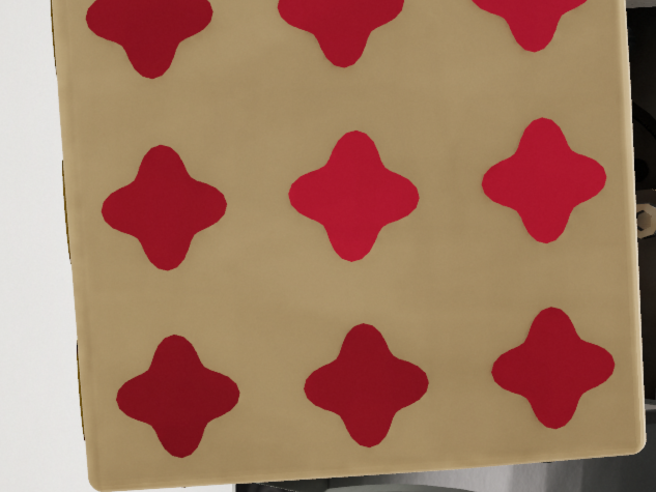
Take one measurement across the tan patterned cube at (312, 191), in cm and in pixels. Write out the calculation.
Real size ≈ 5.6 cm
Edge pixels: (64, 207), (634, 172)
Size in the image = √((634 - 64)² + (207 - 172)²) = 571 px
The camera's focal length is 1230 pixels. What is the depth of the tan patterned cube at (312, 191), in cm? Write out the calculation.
Depth = focal length · real size / size in the image = 1230 · 5.6 / 571 = 12.1 cm
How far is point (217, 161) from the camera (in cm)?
11.9
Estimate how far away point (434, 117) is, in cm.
11.9
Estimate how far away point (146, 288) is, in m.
0.120
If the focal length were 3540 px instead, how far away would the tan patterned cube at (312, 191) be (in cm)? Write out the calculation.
Depth = focal length · real size / size in the image = 3540 · 5.6 / 571 = 34.7 cm
